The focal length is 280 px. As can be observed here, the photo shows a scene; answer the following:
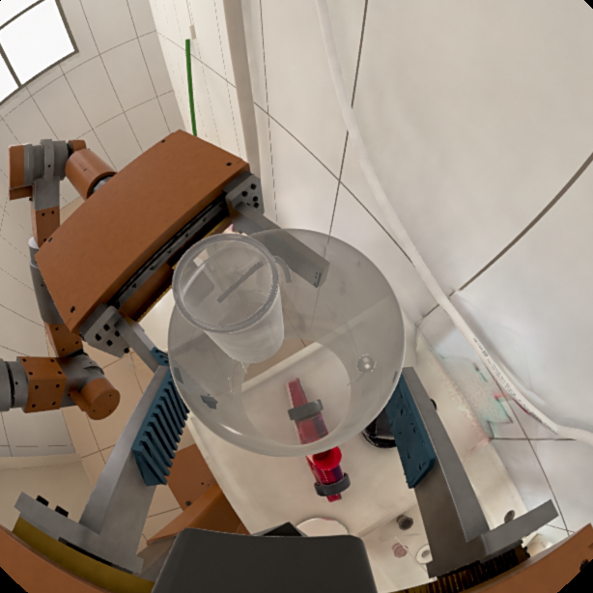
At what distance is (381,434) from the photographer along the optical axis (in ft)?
1.321

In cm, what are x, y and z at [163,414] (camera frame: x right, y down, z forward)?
(-4.7, 4.3, 8.6)

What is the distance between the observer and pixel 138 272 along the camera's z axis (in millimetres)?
148

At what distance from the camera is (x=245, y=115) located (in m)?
0.631

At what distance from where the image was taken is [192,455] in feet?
3.527

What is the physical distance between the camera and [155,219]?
0.153 metres

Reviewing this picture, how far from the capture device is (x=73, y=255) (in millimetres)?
143

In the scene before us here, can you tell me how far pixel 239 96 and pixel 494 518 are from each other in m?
1.186

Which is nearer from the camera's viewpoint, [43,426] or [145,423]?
[145,423]

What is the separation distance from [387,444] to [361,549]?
51.8 cm

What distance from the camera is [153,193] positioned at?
0.162m

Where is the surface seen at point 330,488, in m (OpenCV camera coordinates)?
(0.048, 0.267, 0.326)

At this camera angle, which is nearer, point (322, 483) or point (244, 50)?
point (322, 483)

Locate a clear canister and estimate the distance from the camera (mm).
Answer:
[328,352], 90 mm

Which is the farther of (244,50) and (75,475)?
(75,475)

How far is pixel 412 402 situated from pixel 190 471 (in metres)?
1.330

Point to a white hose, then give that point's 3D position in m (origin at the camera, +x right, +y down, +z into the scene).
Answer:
(428,280), at (0.180, -0.020, 0.354)

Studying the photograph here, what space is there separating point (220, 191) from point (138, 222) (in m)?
0.057

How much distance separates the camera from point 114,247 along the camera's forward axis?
145 mm
